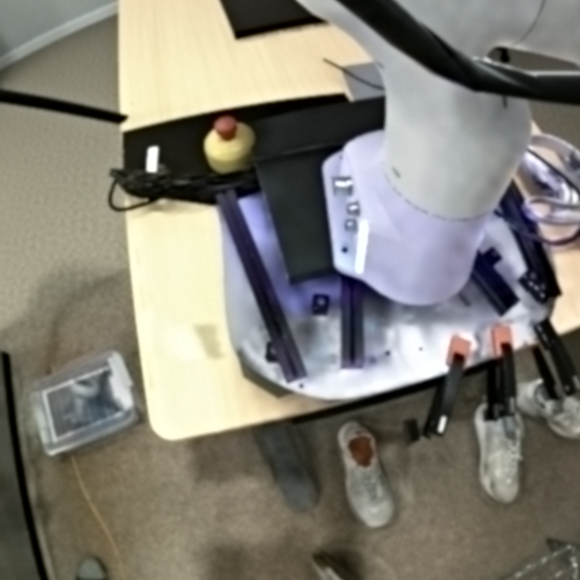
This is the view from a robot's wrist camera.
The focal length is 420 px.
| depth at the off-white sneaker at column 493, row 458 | 98.4 centimetres |
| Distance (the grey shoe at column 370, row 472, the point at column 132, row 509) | 69.5 centimetres |
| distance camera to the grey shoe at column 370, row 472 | 96.1 centimetres |
